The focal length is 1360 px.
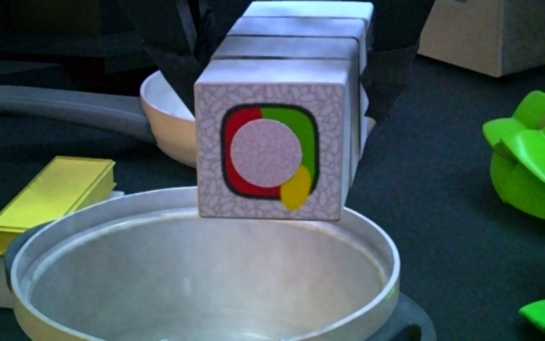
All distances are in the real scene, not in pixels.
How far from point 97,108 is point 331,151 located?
316 millimetres

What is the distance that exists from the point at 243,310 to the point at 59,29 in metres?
0.32

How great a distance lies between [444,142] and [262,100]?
35.4cm

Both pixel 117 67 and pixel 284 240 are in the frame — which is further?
pixel 117 67

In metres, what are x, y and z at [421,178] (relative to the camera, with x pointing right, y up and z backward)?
(0.069, -0.004, -0.627)

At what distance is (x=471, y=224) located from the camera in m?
0.58

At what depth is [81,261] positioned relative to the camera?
0.44m

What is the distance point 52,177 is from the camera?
541mm

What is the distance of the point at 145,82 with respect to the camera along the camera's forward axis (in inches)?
26.06

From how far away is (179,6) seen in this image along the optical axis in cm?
34.1

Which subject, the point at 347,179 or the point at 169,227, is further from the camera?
the point at 169,227

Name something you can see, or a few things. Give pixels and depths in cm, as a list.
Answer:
- long segmented block [277,138]: 33.1 cm

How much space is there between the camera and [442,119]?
0.70m

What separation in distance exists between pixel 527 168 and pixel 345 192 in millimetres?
235

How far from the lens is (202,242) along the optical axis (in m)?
0.47

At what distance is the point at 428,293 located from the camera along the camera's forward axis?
517mm

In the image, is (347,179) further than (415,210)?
No

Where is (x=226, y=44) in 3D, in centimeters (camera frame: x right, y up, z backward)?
(-1.2, 3.3, -36.0)
